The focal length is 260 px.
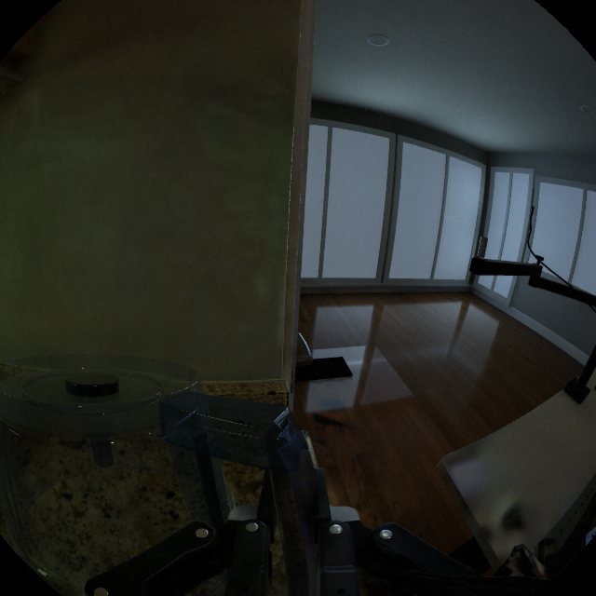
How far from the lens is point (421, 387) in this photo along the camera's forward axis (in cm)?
171.4

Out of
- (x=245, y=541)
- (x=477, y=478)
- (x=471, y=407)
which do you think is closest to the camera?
(x=245, y=541)

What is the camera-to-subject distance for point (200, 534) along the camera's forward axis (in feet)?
0.21

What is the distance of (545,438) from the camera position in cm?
29.5

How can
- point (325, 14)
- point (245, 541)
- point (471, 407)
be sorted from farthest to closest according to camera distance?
point (471, 407)
point (325, 14)
point (245, 541)

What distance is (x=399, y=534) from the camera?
2.49 inches

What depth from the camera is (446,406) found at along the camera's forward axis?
151.1cm

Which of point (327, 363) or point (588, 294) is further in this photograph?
point (327, 363)

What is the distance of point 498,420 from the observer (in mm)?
1312

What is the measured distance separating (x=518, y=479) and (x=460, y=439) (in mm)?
1315

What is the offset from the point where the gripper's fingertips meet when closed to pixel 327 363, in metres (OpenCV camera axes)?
(0.227, 0.408, 1.850)

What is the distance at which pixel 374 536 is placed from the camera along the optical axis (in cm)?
6.4

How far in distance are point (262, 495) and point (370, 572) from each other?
0.06m

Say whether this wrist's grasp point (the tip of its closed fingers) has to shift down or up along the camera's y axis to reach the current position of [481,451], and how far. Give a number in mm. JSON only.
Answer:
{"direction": "down", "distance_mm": 161}

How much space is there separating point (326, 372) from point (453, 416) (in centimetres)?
97.1

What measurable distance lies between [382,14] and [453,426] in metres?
2.56

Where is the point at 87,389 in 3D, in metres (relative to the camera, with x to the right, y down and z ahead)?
(-0.132, 0.058, 0.120)

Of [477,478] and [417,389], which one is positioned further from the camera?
[417,389]

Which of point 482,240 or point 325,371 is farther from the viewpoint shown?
point 325,371

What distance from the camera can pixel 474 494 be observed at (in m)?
0.24

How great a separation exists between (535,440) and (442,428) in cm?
125.2

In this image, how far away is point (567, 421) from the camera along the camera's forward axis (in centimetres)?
31.1

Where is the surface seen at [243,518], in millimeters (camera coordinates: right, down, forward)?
(-23, 91, 80)

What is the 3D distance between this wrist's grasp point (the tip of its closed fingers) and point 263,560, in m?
0.06

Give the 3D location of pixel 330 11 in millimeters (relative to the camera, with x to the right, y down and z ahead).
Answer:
(187, -1664, 853)

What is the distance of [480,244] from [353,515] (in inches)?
14.71

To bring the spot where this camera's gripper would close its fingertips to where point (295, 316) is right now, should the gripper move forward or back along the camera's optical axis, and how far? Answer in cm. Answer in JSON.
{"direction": "forward", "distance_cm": 29.3}
